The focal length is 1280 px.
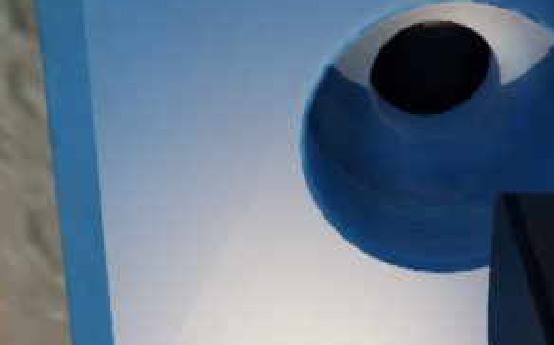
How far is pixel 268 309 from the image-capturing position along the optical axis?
0.178m

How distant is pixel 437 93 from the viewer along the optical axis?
19.7 cm

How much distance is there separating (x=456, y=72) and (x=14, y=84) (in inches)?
3.04

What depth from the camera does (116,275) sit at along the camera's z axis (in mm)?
175

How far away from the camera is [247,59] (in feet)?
0.529

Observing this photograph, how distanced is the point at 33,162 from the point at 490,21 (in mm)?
90

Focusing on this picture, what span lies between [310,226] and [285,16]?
0.098ft

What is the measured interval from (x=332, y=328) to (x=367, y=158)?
0.027 metres

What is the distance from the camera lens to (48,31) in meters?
0.166

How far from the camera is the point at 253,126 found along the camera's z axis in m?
0.165

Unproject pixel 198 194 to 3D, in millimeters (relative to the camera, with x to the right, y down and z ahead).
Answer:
(-10, 3, 170)

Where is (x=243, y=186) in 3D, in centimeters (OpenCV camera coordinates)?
(-0.4, 0.2, 16.9)

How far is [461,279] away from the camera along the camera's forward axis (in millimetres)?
175

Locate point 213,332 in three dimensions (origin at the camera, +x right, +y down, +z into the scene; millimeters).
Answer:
(-9, 22, 179)

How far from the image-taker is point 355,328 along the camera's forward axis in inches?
7.05

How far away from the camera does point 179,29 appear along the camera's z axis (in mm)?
159
